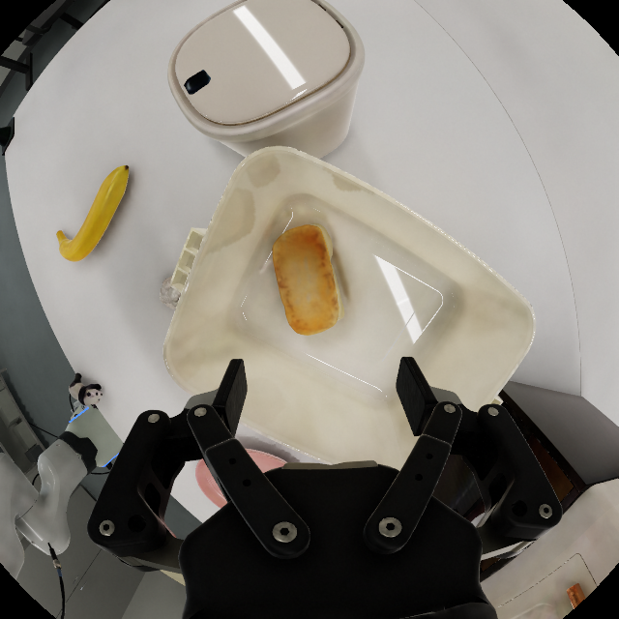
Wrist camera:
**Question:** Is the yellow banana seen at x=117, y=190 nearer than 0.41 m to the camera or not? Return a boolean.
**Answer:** True

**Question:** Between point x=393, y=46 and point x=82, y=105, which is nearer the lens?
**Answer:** point x=393, y=46

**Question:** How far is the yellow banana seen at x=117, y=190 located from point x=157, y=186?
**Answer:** About 0.05 m.

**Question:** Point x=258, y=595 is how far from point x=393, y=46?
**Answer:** 0.44 m

